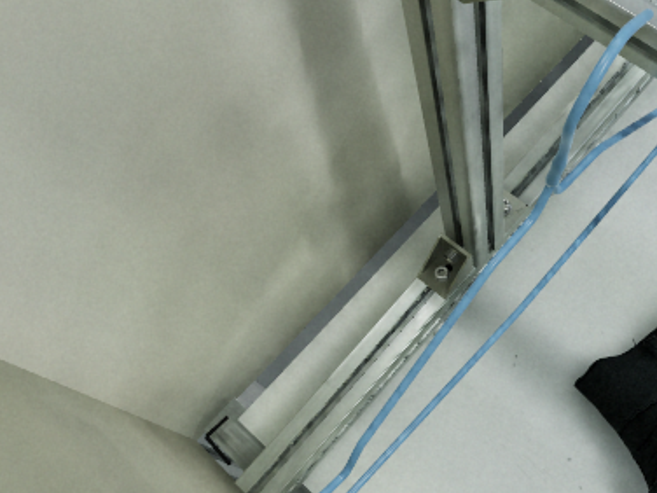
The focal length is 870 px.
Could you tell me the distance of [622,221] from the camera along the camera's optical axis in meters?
0.846

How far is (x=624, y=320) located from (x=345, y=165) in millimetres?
302

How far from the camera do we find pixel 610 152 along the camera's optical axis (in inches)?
34.35

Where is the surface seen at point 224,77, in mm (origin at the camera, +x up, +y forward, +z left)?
(108, 561, 66)

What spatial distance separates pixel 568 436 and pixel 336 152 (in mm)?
333

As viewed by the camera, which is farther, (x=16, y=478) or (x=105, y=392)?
(x=105, y=392)

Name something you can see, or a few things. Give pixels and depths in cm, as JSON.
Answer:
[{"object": "light blue hanger", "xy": [591, 84], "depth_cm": 28.3}]

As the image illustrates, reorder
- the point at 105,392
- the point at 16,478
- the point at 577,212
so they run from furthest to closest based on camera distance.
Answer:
the point at 577,212, the point at 105,392, the point at 16,478

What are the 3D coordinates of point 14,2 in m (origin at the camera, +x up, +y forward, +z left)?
(0.113, 0.409, 0.145)

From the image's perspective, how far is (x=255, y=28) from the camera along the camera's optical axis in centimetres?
55.3

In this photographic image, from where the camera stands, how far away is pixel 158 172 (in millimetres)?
573

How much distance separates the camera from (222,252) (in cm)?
70.6

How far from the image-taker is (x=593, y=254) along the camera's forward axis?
840 millimetres

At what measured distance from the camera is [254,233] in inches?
28.53

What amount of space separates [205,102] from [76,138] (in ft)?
0.319

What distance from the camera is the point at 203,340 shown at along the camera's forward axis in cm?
78.3

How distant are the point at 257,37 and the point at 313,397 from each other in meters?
0.367
